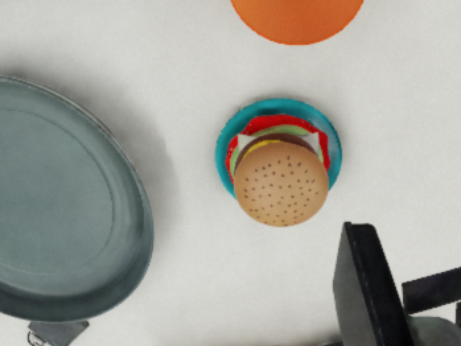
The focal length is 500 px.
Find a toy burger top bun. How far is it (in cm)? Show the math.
Location: (289, 197)
Opposite edges: (234, 184), (328, 184)
Size in the image = 328 - 234 = 94 px
Real size ≈ 6.5 cm
Distance from the camera = focal length × real size / size in the image = 500 × 6.5 / 94 = 34.6 cm
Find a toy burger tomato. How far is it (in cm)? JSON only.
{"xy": [274, 120], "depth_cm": 35.9}
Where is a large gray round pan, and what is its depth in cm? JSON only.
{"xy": [1, 151], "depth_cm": 39.1}
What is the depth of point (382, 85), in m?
0.369
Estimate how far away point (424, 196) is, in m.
0.412
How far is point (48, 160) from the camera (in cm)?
39.4
